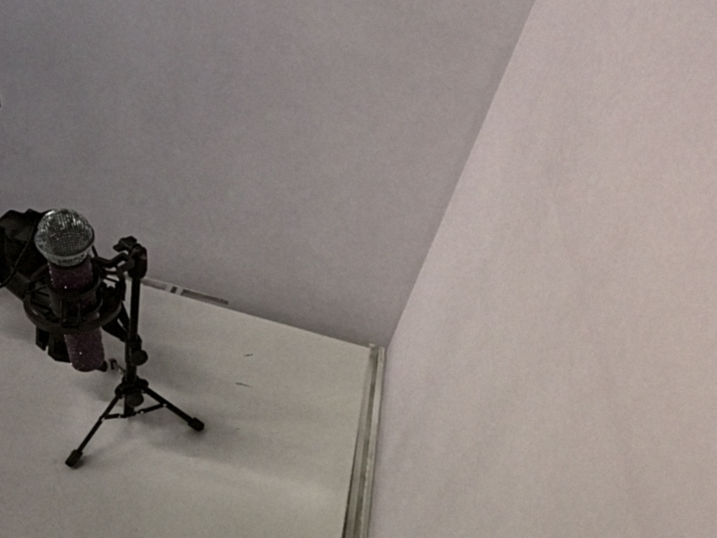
Looking at this photo, what's the depth of point (201,328)?
A) 209.7 centimeters
B) 107.6 centimeters
B) 107.6 centimeters
Say whether the black tripod stand at (131,381) sits closer to the lens than the purple glitter microphone at (71,241) does.
A) No
B) Yes
A) No
Need depth of point (30,477) from the camera.
A) 57.4 centimeters
B) 81.3 centimeters
B) 81.3 centimeters
Compute the depth of point (59,370) in camera coordinates.
A) 138.6 centimeters
B) 64.1 centimeters
C) 94.3 centimeters
D) 203.8 centimeters
C) 94.3 centimeters
